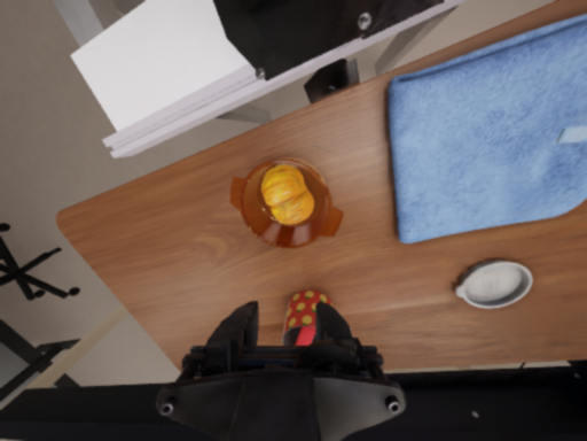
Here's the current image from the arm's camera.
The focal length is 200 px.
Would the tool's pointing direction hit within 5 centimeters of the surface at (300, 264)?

yes

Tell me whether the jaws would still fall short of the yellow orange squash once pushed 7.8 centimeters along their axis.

no

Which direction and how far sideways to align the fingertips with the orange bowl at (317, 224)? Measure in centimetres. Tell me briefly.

It comes to 2.9 centimeters right.

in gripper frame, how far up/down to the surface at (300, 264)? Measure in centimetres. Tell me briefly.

You'd move 1.4 centimeters up.

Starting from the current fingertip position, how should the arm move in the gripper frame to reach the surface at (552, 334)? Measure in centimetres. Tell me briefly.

Approximately 32.3 centimeters right, 7.0 centimeters down and 9.8 centimeters forward.

